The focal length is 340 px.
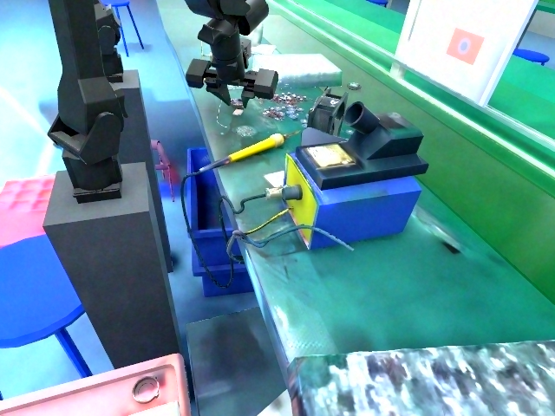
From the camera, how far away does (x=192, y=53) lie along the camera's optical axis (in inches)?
43.76

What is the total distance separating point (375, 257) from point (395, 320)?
97mm

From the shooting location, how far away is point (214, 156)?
635 millimetres

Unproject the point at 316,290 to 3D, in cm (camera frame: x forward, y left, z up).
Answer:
(41.6, -4.8, -10.3)

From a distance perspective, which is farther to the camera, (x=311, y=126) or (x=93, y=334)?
(x=93, y=334)

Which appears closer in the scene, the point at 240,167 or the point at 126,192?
the point at 126,192

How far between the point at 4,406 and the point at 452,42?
45.37 inches

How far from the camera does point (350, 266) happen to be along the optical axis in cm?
45.1

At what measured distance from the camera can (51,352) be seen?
1.058m

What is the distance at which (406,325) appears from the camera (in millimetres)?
388

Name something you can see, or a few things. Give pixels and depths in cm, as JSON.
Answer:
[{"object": "blue soldering station", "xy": [377, 204], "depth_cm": 44.3}, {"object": "yellow soldering iron", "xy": [276, 142], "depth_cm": 65.9}, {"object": "white rectangular box", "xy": [299, 71], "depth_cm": 93.5}, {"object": "black soldering iron stand", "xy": [333, 165], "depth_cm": 43.4}]

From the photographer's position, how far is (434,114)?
0.873 m

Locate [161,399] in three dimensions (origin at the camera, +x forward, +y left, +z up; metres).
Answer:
(0.500, 0.172, -0.286)

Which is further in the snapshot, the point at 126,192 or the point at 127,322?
the point at 127,322

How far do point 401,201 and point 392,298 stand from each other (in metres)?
0.129

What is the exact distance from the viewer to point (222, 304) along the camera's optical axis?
123.9cm

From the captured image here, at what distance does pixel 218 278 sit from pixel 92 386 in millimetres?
702

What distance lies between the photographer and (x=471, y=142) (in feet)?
2.512
